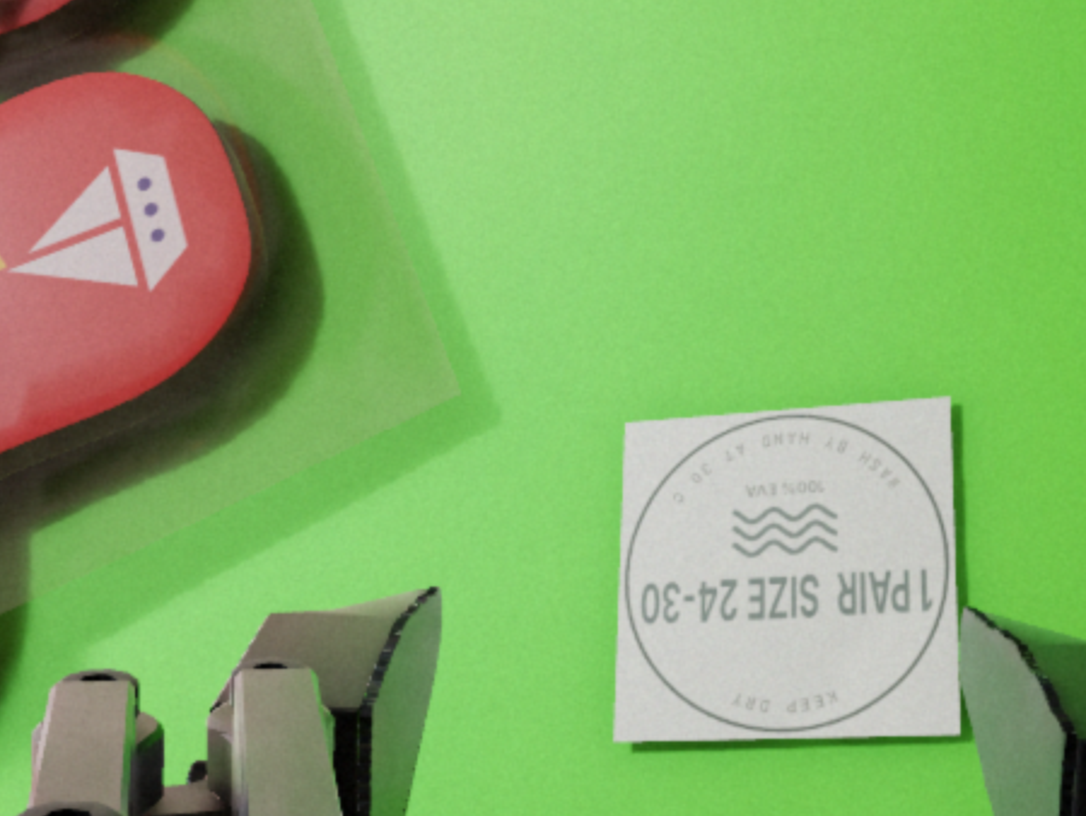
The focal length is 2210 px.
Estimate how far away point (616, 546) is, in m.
0.33
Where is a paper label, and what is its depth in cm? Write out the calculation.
Pixel: (833, 573)
Opposite edges: (620, 573), (955, 565)
Size in pixels = sqrt((955 - 620)**2 + (573 - 565)**2) = 335 px
Actual size ~ 4.9 cm
Distance from the camera = focal length * actual size / size in pixels = 2210 * 4.9 / 335 = 32.3 cm
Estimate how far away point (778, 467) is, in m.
0.33
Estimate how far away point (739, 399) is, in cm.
33.4
